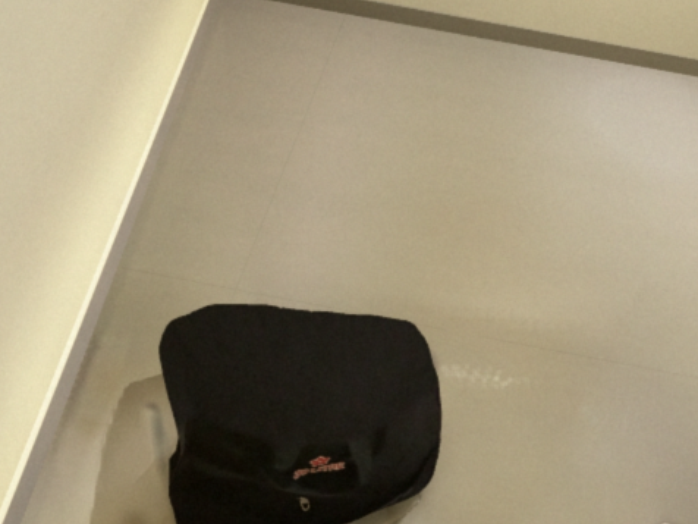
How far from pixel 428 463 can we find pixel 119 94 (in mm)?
1000

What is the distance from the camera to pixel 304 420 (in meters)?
0.91

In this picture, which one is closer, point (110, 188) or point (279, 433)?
point (279, 433)

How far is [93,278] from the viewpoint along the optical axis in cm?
132.6

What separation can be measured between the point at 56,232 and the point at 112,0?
0.50 m

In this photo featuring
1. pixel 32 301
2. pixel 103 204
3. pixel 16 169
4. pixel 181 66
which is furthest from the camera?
pixel 181 66

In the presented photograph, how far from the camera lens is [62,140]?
1.15 meters

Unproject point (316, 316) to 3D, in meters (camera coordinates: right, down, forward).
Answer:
(-0.057, 0.100, 1.144)

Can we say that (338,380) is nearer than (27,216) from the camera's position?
Yes

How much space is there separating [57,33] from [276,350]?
0.65 metres

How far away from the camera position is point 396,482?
1045 millimetres

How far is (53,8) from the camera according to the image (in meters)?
1.08

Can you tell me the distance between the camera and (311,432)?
2.953 ft

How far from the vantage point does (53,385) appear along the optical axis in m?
1.18

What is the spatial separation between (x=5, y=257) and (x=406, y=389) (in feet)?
2.16

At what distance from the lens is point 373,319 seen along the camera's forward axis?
46.06 inches

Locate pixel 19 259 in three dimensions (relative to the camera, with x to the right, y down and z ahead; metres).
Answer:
(-0.518, -0.004, 1.037)
